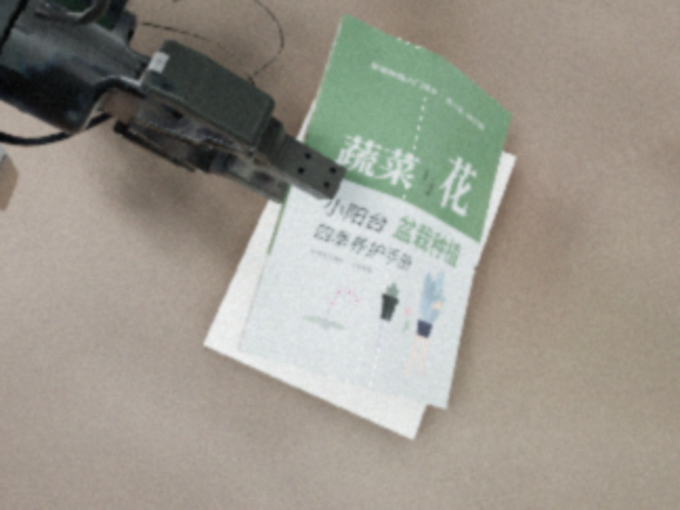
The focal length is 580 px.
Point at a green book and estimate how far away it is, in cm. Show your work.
Location: (385, 99)
Edge pixels: (341, 379), (436, 55)
Span in the image = √((436 - 341)² + (379 - 55)²) = 338 px
Real span ≈ 23.6 cm
Distance = focal length · real span / span in the image = 580 · 23.6 / 338 = 40.5 cm
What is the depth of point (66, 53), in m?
0.28
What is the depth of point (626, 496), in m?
0.44
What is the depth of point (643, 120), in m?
0.51
